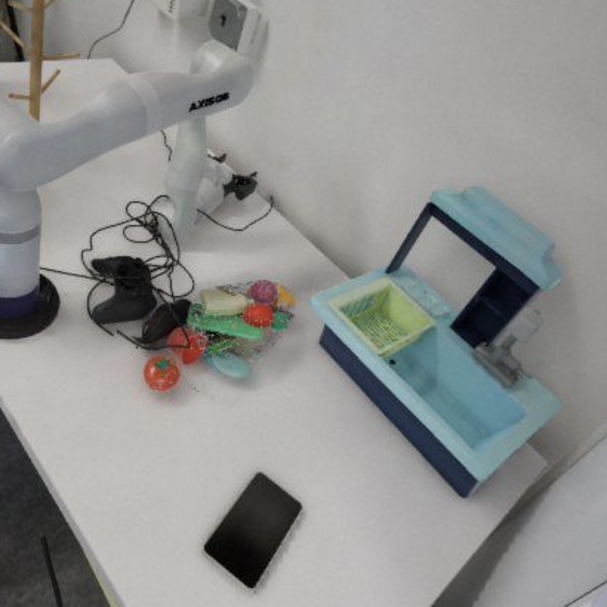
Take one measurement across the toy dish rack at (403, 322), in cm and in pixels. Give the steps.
Physical size ≈ 15.0 cm
Edge pixels: (357, 288), (412, 343)
Size in pixels = sqrt((412 - 357)^2 + (343 - 288)^2) = 78 px
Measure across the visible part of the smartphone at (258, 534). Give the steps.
Physical size ≈ 8.6 cm
Edge pixels: (226, 511), (278, 549)
Size in pixels = sqrt((278 - 226)^2 + (549 - 511)^2) = 64 px
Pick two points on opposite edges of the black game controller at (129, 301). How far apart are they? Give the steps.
Physical size ≈ 8.7 cm
Edge pixels: (105, 301), (156, 301)
Size in pixels = 156 - 105 = 51 px
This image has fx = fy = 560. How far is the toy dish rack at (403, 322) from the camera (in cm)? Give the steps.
Distance from the camera = focal length * physical size / size in pixels = 560 * 15.0 / 78 = 107.7 cm
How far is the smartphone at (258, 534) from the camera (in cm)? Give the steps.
Distance from the camera = focal length * physical size / size in pixels = 560 * 8.6 / 64 = 75.2 cm
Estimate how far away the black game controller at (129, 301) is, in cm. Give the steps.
Distance from the camera = focal length * physical size / size in pixels = 560 * 8.7 / 51 = 95.5 cm
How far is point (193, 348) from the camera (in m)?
0.98
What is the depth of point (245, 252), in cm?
122.8
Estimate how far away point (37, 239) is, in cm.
84.1
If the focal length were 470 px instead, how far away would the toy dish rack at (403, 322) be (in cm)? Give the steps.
Distance from the camera = focal length * physical size / size in pixels = 470 * 15.0 / 78 = 90.4 cm
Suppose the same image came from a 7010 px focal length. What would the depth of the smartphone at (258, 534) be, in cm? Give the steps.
Distance from the camera = focal length * physical size / size in pixels = 7010 * 8.6 / 64 = 942.0 cm
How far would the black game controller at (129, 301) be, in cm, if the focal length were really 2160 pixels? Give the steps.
Distance from the camera = focal length * physical size / size in pixels = 2160 * 8.7 / 51 = 368.5 cm
